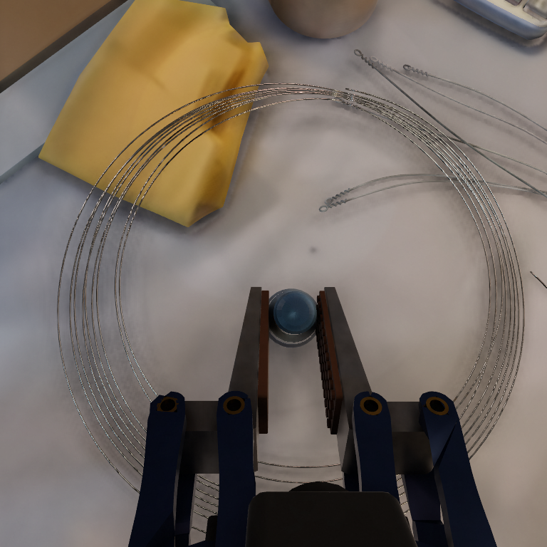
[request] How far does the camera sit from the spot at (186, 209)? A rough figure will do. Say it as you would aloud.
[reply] nineteen centimetres
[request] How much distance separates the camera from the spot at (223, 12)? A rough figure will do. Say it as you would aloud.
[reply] twenty-one centimetres
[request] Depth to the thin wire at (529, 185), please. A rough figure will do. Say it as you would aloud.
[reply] twenty centimetres
